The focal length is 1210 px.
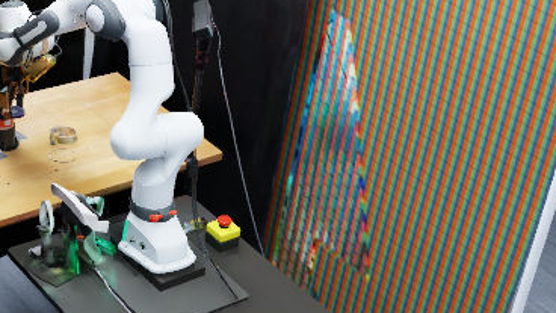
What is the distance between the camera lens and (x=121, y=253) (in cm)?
337.4

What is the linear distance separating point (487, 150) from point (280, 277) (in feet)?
2.238

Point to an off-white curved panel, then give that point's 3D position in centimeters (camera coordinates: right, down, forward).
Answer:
(74, 206), at (-52.6, 13.0, 316.4)

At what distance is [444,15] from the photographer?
11.135ft

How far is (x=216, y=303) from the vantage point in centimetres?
324.3

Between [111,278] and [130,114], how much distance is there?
46.0cm

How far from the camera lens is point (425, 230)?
3647 mm

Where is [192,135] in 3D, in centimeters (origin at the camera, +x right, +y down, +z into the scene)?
(-22.4, -5.5, 320.5)

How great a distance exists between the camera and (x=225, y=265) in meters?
3.416

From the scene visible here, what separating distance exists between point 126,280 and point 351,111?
944 millimetres

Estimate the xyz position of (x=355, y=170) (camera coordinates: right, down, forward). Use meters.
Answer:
(0.246, 0.043, 3.825)

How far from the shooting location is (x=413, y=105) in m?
3.574

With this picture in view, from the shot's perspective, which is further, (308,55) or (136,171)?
(308,55)

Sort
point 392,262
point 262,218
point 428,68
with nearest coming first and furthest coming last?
1. point 428,68
2. point 392,262
3. point 262,218

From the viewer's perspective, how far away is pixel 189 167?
3.820m

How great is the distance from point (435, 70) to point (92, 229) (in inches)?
41.99

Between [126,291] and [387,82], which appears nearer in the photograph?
[126,291]

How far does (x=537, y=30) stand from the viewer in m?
3.160
